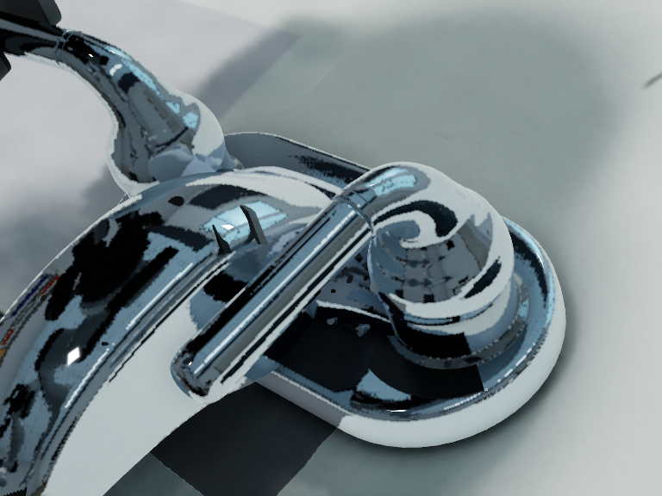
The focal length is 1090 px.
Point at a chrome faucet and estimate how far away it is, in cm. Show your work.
Position in the image: (367, 341)
Edges: (59, 253), (546, 253)
Size in the image = 546 - 59 = 487 px
Real size ≈ 11.5 cm
Depth = focal length · real size / size in the image = 1090 · 11.5 / 487 = 25.7 cm
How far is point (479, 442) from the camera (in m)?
0.25
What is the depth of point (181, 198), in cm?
24.9
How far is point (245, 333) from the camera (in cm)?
20.0
